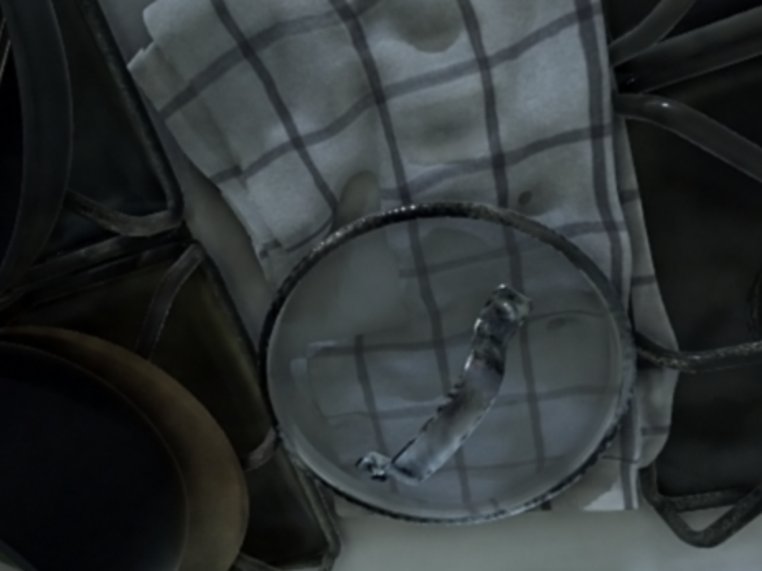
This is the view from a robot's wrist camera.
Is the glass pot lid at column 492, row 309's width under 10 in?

yes

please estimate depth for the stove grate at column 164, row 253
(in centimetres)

about 22.8 cm

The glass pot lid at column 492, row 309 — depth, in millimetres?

about 190 mm

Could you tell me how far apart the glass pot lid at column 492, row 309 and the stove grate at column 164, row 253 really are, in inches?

about 6.0 in

